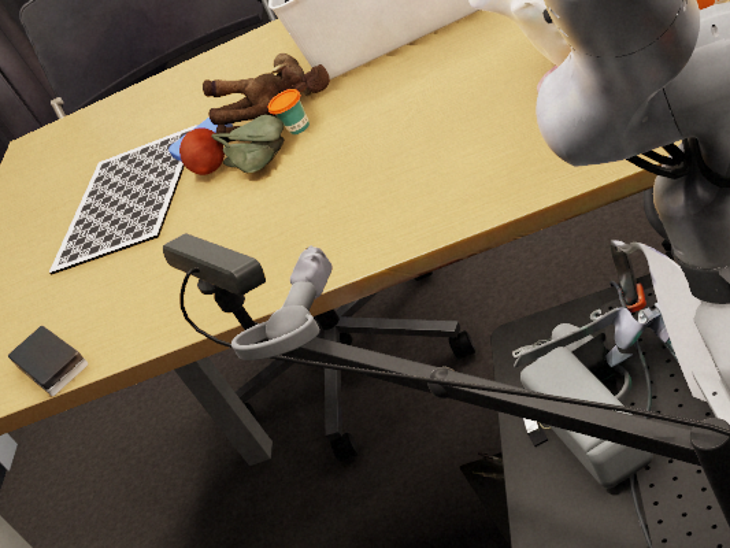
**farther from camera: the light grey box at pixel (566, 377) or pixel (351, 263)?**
pixel (351, 263)

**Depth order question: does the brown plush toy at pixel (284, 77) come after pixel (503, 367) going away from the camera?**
yes

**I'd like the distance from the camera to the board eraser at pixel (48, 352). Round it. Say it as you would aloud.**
one hundred eighty-two centimetres

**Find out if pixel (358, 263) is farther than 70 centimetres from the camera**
yes

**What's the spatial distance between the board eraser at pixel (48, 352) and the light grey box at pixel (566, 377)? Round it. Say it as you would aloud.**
eighty centimetres

